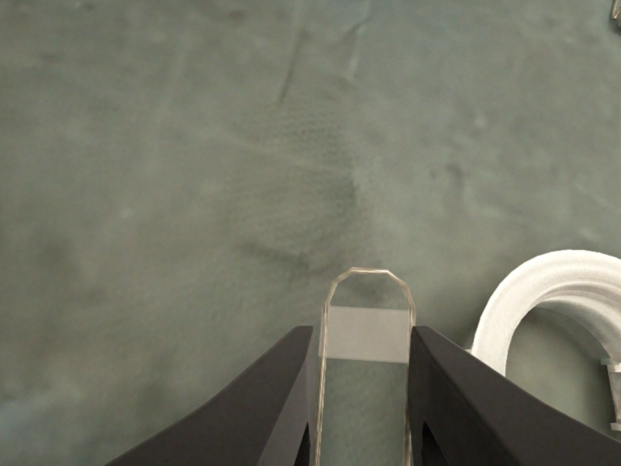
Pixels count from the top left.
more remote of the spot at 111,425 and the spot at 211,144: spot at 211,144
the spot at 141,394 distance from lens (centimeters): 11
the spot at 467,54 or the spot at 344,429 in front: spot at 344,429
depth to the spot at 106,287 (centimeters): 12
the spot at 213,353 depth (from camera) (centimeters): 12
